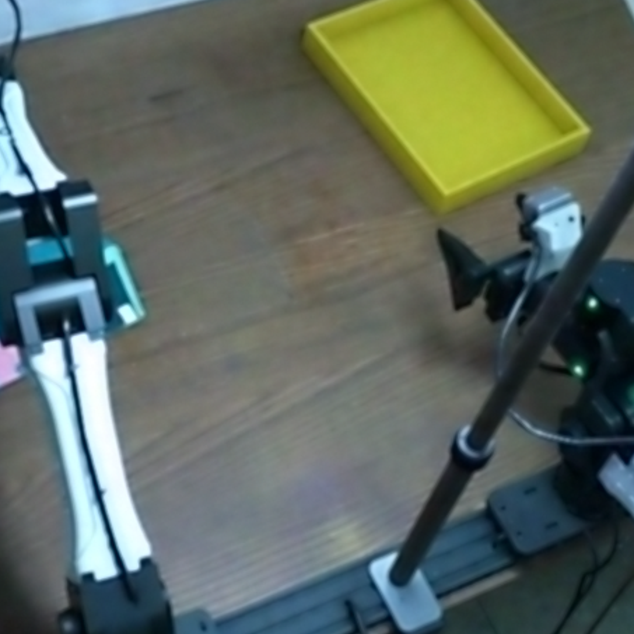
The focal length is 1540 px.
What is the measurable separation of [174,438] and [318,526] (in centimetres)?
16.8

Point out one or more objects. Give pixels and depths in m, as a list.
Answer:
- box (434, 81): 1.869 m

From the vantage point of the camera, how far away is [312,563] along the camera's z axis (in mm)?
1502

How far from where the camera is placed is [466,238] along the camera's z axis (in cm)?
175.1

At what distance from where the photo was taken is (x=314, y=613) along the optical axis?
4.785 ft

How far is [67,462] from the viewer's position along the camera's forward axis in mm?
1248

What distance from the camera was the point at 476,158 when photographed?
1.812m

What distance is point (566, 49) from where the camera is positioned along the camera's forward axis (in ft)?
6.386

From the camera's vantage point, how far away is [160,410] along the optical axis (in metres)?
1.562

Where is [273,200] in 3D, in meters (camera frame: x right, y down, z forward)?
(-0.049, -0.131, 1.732)

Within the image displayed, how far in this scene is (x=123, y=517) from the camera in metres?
1.261

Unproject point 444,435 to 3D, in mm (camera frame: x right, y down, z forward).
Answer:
(131, 122, 1604)
